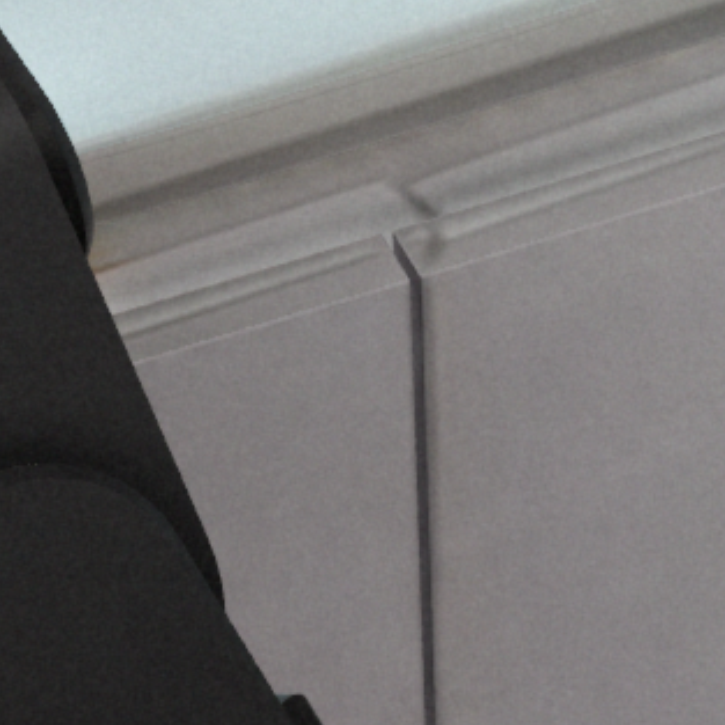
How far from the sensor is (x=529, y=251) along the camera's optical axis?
1.18 m

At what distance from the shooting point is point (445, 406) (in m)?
1.20

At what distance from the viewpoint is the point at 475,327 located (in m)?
1.19

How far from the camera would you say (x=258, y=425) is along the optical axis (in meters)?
1.18

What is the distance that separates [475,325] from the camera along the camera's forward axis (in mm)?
1187

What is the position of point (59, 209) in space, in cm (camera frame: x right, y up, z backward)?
(-4.2, 2.1, -77.4)

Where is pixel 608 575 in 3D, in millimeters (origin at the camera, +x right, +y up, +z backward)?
(55, -48, -1259)

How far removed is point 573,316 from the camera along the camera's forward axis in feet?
3.93

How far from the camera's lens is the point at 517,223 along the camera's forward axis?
1182mm

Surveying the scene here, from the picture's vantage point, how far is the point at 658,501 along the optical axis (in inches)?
49.18

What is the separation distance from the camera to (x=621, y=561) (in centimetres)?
125.8
